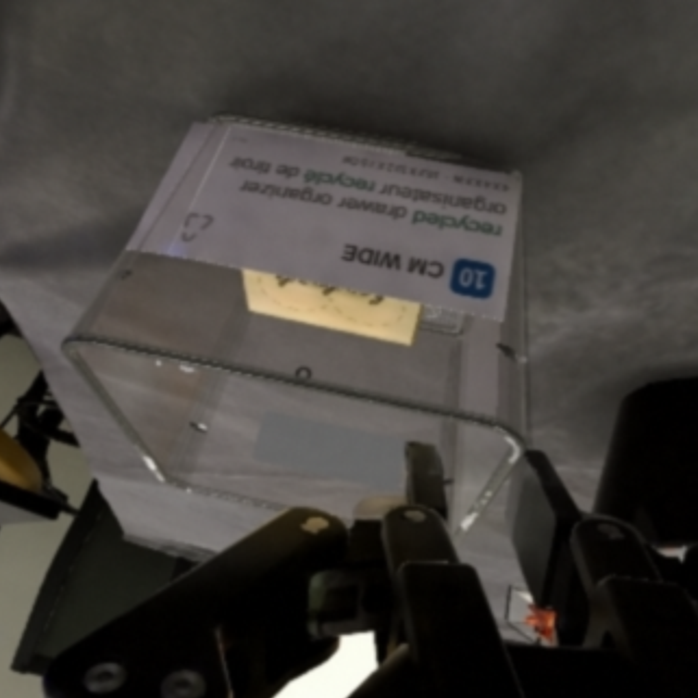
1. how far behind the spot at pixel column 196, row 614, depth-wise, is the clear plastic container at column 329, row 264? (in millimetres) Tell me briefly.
Around 59 mm deeper.
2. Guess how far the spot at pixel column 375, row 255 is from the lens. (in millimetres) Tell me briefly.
The spot at pixel column 375, row 255 sits about 151 mm away.
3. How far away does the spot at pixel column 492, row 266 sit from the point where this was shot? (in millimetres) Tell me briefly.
151 mm, roughly.
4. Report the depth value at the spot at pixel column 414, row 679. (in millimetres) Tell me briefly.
Close to 82 mm.
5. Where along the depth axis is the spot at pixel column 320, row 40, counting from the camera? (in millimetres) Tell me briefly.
About 161 mm from the camera.
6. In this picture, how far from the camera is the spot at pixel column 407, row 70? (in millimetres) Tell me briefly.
The spot at pixel column 407, row 70 sits about 163 mm away.
